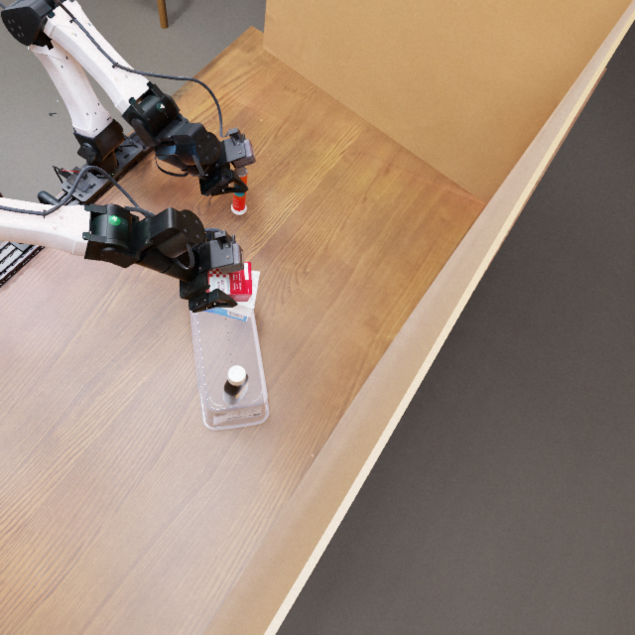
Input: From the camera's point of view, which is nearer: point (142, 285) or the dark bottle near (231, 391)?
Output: The dark bottle near (231, 391).
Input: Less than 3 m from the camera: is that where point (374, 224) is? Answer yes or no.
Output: Yes.
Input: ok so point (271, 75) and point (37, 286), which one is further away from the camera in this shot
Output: Point (271, 75).
